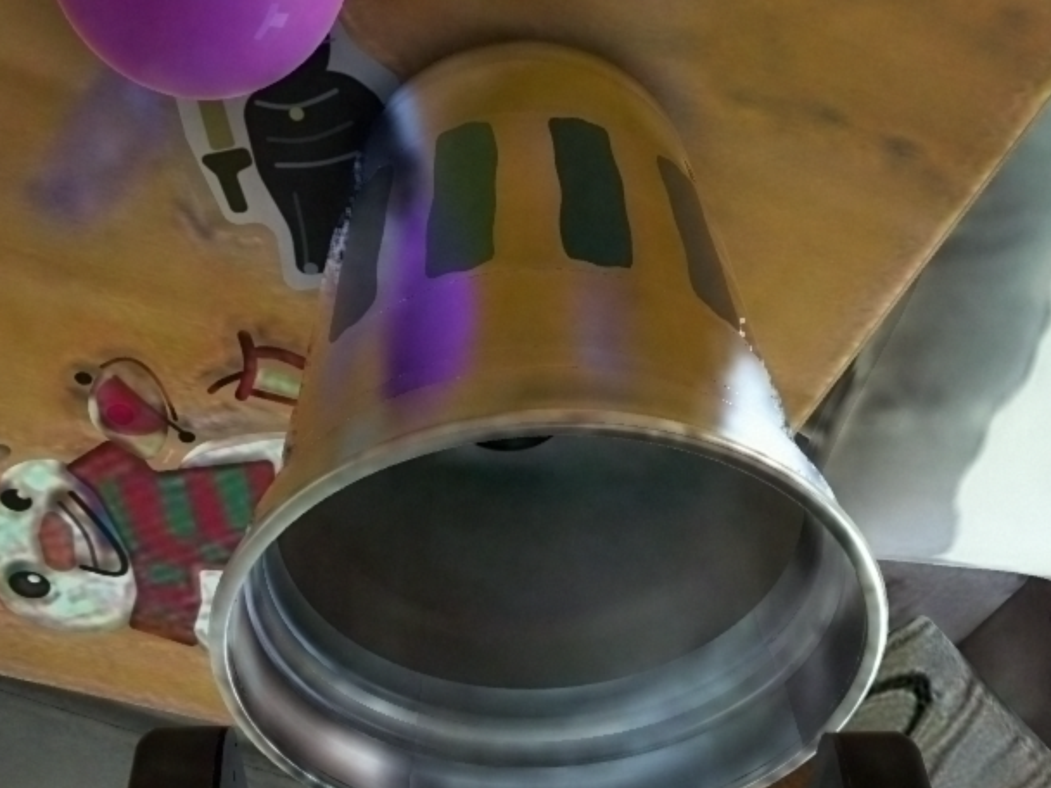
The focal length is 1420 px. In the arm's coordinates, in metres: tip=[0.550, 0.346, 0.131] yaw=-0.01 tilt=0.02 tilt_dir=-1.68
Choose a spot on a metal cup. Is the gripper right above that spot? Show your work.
Metal cup: pixel (521, 277)
Spot straight below the gripper: above the image
Offset right in the image ≈ 0.004 m
Offset up in the image ≈ -0.022 m
Image right, in the arm's axes = (cos(yaw), sin(yaw)) = (cos(-0.01), sin(-0.01)) = (1.000, -0.010)
Image up, in the arm's axes = (-sin(yaw), cos(yaw)) = (0.010, 1.000)
Move = offset right · image right + offset up · image up = 0.004 · (1.000, -0.010) + (-0.022) · (0.010, 1.000) = (0.004, -0.022) m
New position = tip + move = (0.550, 0.346) + (0.004, -0.022) = (0.554, 0.324) m
Length of the move = √(0.004² + (-0.022)²) = 0.022 m
Lined up (within 0.02 m)? 0.022 ≥ 0.02, so no
